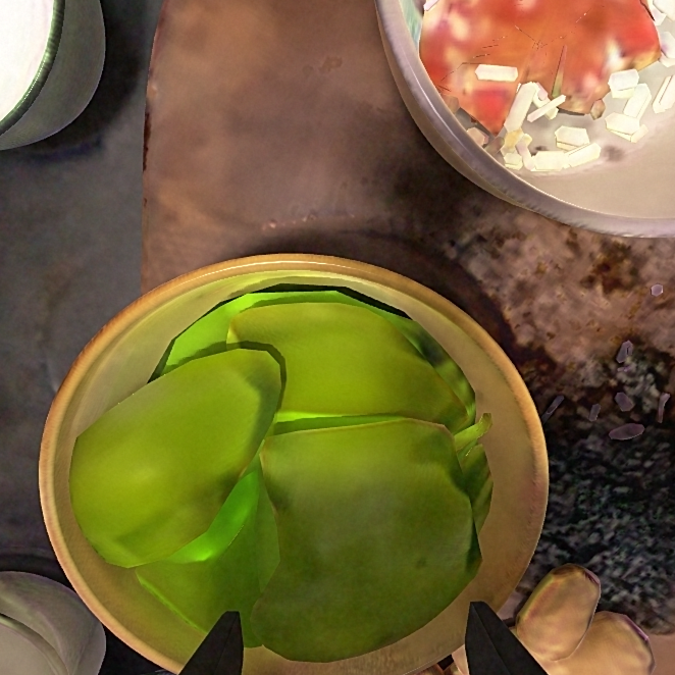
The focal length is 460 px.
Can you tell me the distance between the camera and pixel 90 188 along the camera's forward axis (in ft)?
0.710

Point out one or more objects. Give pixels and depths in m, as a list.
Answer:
- lettuce leaf (376, 560): 0.108 m

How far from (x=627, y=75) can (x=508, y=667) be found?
140 millimetres

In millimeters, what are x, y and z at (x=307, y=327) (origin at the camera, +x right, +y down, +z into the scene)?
(-7, -2, 103)

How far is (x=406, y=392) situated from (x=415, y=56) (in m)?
0.065

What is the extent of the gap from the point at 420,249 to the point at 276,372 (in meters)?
0.070

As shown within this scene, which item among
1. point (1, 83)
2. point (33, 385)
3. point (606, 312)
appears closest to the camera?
point (606, 312)

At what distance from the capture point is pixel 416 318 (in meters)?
0.130

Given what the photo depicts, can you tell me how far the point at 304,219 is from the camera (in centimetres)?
14.4

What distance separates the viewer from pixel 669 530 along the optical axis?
0.561 ft

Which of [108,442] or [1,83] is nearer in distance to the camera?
[108,442]

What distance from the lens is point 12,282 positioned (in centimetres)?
22.8

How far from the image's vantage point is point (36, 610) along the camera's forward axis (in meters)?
0.250

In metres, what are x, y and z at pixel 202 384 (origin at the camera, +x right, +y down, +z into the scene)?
(-0.029, 0.011, 0.100)

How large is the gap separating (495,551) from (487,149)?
0.106 meters

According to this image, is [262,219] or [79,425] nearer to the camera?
[79,425]

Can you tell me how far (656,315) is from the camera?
0.150 m

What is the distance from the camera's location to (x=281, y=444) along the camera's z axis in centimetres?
10.2
